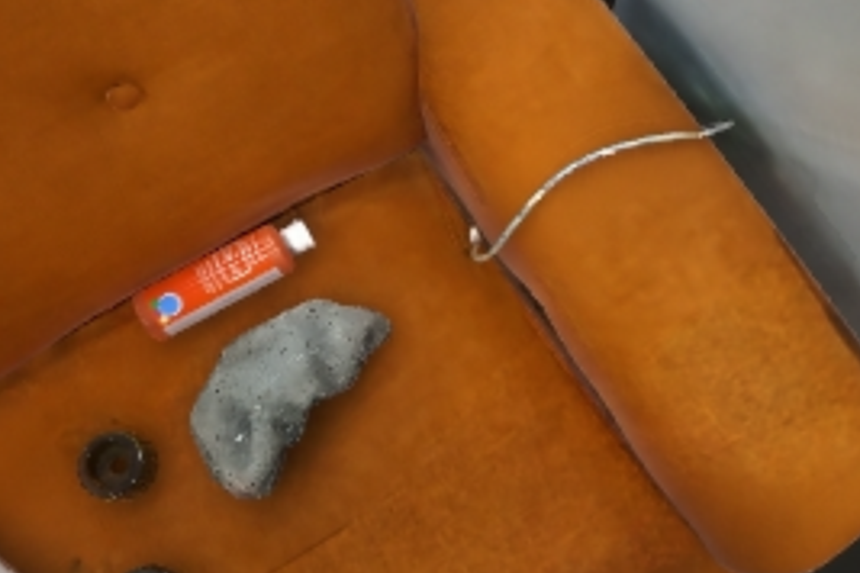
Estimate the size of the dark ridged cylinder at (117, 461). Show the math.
Actual size ≈ 6.0 cm
Opposite edges: (117, 432), (117, 502)
Size in pixels = 502 − 432 = 70 px
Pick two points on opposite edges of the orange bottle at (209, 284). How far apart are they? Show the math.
Actual size ≈ 14.2 cm
Opposite edges: (140, 321), (285, 244)
Size in pixels = √((285 − 140)² + (321 − 244)²) = 164 px
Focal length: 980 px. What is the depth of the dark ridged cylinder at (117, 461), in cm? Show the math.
Distance from the camera = focal length × actual size / size in pixels = 980 × 6.0 / 70 = 84.0 cm
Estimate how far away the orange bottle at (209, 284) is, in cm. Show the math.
Distance from the camera = focal length × actual size / size in pixels = 980 × 14.2 / 164 = 84.9 cm
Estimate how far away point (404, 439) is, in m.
0.892
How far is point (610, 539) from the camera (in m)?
0.885
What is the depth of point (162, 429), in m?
0.891
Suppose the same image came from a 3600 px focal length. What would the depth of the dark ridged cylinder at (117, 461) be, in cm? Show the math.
Distance from the camera = focal length × actual size / size in pixels = 3600 × 6.0 / 70 = 308.6 cm
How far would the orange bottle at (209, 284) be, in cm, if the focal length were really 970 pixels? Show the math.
Distance from the camera = focal length × actual size / size in pixels = 970 × 14.2 / 164 = 84.0 cm
